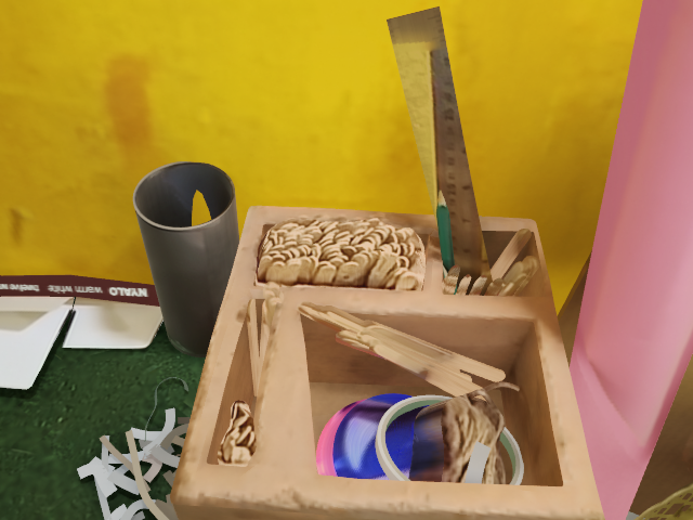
| depth at the grey pipe seen at (172, 242) (centimetres) | 36.8 |
| Euclidean distance the grey pipe seen at (172, 242) to the wooden sticks seen at (417, 351) (centimetres) | 15.6 |
| the wooden sticks seen at (417, 351) distance from viewpoint (centimetres) | 38.2 |
| depth offset the surface at (433, 310) relative to the surface at (665, 81) (centimetres) | 13.1 |
